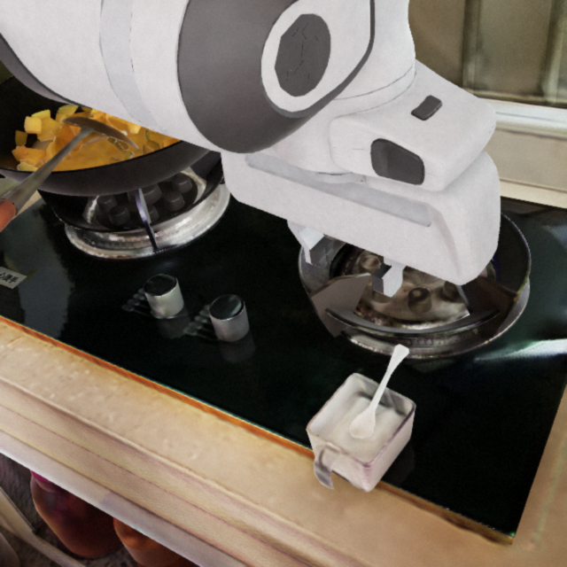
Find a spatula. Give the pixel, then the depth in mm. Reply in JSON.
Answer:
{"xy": [89, 126], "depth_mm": 745}

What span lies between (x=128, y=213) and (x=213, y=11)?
2.157 feet

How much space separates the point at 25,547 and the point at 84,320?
2.938 feet

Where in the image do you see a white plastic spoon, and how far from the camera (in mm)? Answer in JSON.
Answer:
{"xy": [367, 430], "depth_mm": 541}

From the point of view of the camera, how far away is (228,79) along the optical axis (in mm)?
241

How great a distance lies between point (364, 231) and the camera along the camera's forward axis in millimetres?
411

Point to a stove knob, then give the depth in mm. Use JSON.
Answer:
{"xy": [171, 299], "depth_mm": 705}

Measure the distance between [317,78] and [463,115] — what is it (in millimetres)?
113

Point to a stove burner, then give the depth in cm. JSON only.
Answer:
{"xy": [214, 174], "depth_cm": 86.2}

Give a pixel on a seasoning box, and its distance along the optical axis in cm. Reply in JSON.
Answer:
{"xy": [398, 416], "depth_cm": 55.0}

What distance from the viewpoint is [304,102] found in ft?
0.874

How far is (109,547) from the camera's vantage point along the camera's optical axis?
1176 millimetres

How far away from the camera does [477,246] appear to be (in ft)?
1.201

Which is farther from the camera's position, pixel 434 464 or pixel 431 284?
pixel 431 284

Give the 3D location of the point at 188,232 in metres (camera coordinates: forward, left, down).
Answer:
(0.826, 0.123, -0.066)

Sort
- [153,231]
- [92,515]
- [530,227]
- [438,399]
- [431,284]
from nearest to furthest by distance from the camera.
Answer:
[438,399] < [431,284] < [530,227] < [153,231] < [92,515]

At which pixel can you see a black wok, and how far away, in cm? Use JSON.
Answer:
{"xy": [137, 177], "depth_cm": 68.9}

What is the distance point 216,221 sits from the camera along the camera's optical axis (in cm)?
84.3

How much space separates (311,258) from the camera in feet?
1.585

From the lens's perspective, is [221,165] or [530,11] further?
[221,165]

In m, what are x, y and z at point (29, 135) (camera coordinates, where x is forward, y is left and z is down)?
(0.848, 0.337, -0.196)

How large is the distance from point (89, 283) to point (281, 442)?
1.110ft

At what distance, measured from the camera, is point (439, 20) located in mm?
819
